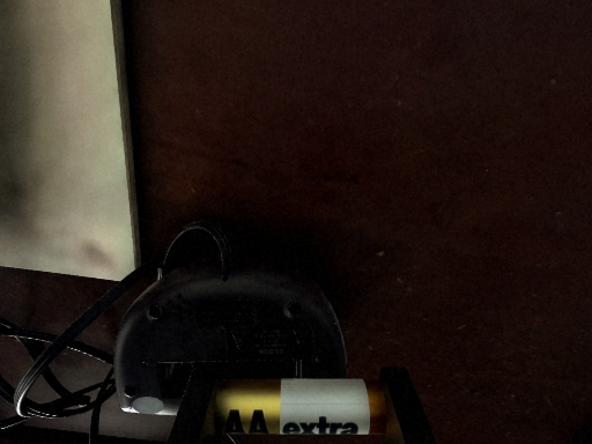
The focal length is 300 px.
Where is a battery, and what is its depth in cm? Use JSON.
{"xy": [354, 398], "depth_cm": 8.3}
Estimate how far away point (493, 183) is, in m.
0.137
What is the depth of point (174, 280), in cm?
11.9
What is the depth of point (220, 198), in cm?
14.0
